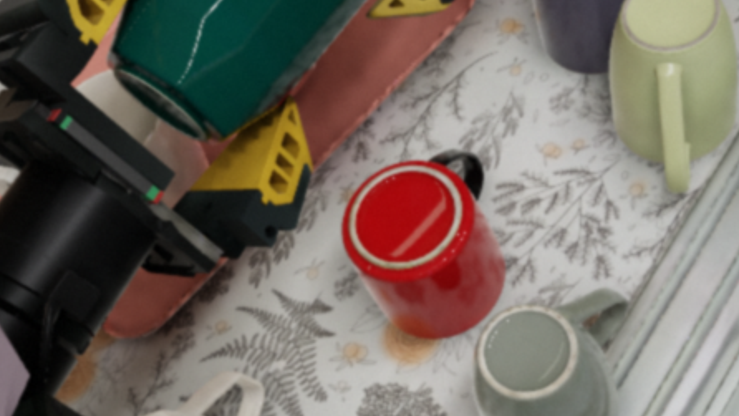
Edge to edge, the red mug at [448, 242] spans 9.0 cm.
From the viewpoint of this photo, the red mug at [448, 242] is 53.6 cm away.
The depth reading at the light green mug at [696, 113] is 57.3 cm.
